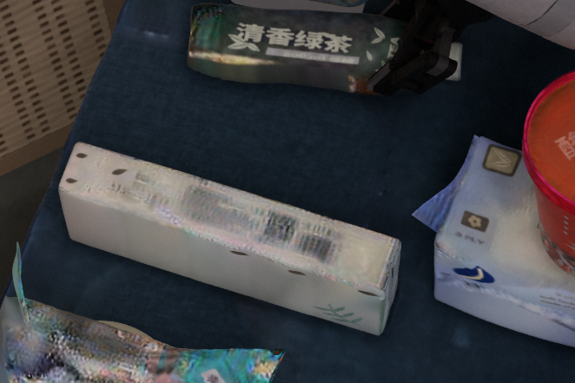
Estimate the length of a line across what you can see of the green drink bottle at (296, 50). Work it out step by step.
Physical size ≈ 6.1 cm
Endpoints: (293, 84), (300, 9)
Size in pixels = √((300 - 293)² + (84 - 9)²) = 75 px
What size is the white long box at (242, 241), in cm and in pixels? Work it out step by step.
Physical size ≈ 27.3 cm
Endpoints: (59, 185), (396, 289)
Size in pixels = √((396 - 59)² + (289 - 185)²) = 353 px
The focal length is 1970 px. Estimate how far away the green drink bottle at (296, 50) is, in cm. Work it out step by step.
Depth = focal length · physical size / size in pixels = 1970 · 6.1 / 75 = 160.2 cm
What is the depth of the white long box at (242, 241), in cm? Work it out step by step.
Depth = focal length · physical size / size in pixels = 1970 · 27.3 / 353 = 152.4 cm
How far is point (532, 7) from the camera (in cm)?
132.2
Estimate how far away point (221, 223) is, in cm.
150.3
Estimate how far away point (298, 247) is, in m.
1.485
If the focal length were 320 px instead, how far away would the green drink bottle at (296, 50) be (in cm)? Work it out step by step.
Depth = focal length · physical size / size in pixels = 320 · 6.1 / 75 = 26.0 cm
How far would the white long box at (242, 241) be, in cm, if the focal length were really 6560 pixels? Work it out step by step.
Depth = focal length · physical size / size in pixels = 6560 · 27.3 / 353 = 507.3 cm
